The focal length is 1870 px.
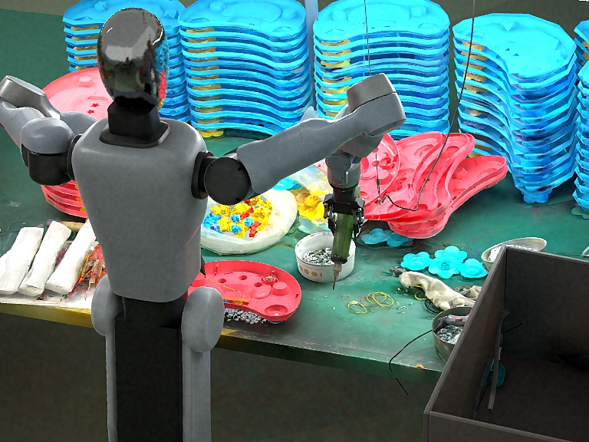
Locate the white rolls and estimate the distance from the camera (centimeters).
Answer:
(69, 273), 448.5 centimeters

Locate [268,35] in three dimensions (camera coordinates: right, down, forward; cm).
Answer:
(-6.6, -47.6, 481.9)

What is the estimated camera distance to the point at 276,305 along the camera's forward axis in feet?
14.351

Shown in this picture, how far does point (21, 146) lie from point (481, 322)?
1053 millimetres

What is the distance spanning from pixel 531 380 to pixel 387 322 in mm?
404

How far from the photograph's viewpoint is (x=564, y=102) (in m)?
4.643

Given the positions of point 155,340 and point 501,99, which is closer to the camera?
point 155,340

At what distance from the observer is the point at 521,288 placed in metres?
4.034

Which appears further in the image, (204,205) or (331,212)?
(331,212)

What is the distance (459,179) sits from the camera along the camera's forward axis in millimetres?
4714

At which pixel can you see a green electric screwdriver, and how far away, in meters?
[340,237], 4.281 meters

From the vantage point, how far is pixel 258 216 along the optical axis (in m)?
4.681

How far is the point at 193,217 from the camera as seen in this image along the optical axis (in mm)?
3924

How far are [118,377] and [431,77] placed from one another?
3.955 feet

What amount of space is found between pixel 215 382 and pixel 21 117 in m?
1.412

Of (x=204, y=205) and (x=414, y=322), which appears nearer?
(x=204, y=205)

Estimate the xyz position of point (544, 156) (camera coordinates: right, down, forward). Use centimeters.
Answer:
(61.8, -15.8, 462.2)

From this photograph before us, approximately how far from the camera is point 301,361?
4.271 m

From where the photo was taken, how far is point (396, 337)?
426.5 centimetres
